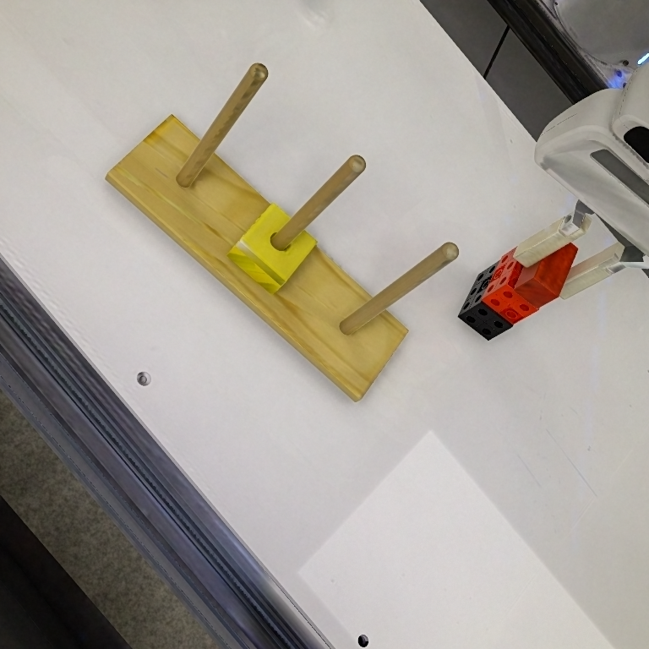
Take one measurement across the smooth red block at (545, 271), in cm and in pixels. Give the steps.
True size ≈ 3.2 cm
Edge pixels: (531, 265), (565, 280)
Size in pixels = √((565 − 531)² + (280 − 265)²) = 37 px
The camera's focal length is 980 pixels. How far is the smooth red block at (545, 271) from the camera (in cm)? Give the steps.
Distance from the camera = focal length × true size / size in pixels = 980 × 3.2 / 37 = 84.8 cm
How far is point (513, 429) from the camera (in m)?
0.904
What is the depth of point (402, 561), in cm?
80.5
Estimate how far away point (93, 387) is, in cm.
74.6
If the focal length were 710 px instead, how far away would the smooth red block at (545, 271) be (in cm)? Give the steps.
Distance from the camera = focal length × true size / size in pixels = 710 × 3.2 / 37 = 61.4 cm
